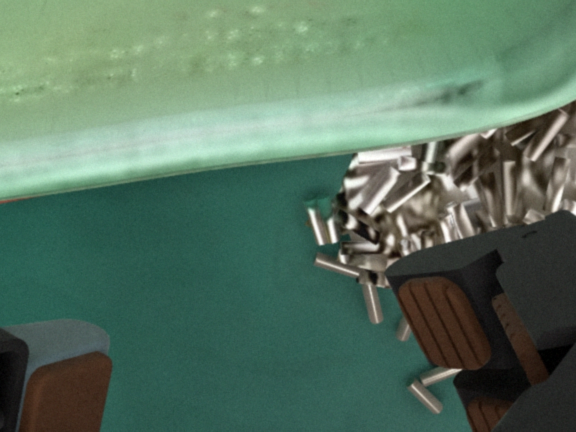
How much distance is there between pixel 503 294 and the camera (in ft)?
0.37

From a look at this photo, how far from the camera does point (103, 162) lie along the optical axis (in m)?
0.18

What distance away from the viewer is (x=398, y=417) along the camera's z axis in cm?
30.9

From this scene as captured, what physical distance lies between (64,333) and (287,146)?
2.63 inches

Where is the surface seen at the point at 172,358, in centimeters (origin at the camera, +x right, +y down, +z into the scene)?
(-4.5, 5.5, 29.9)

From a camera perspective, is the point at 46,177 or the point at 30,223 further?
the point at 30,223

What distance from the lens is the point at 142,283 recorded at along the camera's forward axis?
285 mm

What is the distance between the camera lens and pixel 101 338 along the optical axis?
0.14 meters

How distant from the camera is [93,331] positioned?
14.7 centimetres

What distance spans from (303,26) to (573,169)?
0.340ft

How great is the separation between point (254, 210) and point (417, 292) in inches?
5.49

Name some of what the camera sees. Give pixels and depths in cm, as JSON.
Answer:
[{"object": "single metal pin", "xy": [542, 142], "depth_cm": 24.8}, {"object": "silver metal cylinder", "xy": [329, 265], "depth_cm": 27.5}]

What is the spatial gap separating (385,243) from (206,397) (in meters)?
0.10

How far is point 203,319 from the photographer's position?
0.29m

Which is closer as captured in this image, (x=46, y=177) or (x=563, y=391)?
(x=563, y=391)

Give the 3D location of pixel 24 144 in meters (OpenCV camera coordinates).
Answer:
(-0.062, -0.017, 0.180)

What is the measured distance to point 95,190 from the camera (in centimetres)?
26.9

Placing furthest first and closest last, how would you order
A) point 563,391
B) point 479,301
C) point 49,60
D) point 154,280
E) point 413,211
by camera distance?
1. point 154,280
2. point 413,211
3. point 49,60
4. point 479,301
5. point 563,391
